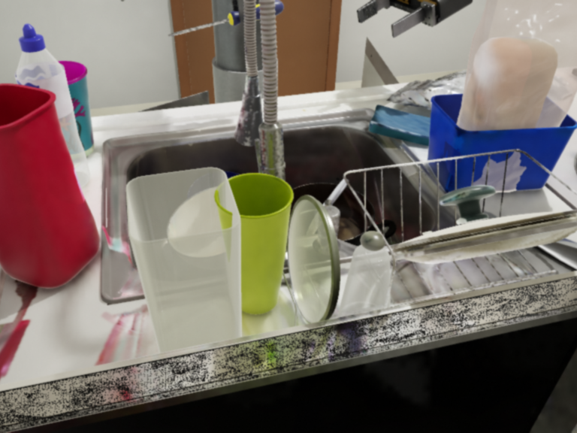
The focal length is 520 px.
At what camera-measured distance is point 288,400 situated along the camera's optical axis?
656 mm

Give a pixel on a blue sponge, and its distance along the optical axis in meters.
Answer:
[383,120], 0.906 meters

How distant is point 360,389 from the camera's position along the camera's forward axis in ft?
2.248

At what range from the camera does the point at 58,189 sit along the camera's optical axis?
56.6 centimetres

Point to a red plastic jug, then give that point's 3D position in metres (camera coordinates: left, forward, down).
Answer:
[47,222], at (0.263, 0.561, 0.006)

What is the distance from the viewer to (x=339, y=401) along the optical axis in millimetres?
690

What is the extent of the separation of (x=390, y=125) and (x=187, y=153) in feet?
1.165

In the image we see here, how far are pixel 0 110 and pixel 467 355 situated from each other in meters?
0.654

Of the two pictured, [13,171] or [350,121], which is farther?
[350,121]

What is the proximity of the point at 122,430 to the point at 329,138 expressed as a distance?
606 millimetres

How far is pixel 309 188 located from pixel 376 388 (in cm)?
39.0

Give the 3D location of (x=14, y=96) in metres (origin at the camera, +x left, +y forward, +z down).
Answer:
(0.303, 0.567, -0.133)

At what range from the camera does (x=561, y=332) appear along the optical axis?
736 millimetres

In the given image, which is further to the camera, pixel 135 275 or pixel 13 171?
pixel 135 275

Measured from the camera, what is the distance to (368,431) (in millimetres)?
760

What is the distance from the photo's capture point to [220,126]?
0.932m

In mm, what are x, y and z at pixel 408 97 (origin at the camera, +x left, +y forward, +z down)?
(-226, 992, -225)

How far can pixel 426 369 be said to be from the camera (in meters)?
0.700

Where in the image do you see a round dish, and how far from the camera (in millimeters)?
(448, 248), 507 millimeters

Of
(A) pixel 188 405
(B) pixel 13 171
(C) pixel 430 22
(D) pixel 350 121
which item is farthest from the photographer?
(D) pixel 350 121
